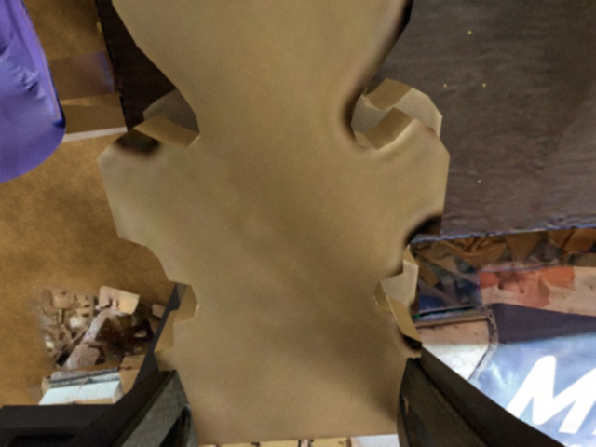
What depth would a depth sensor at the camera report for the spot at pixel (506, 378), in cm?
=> 73.8 centimetres
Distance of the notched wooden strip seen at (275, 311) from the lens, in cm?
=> 7.7 centimetres
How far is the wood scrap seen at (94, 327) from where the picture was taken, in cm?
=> 85.7 centimetres
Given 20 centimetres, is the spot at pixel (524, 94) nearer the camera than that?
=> yes
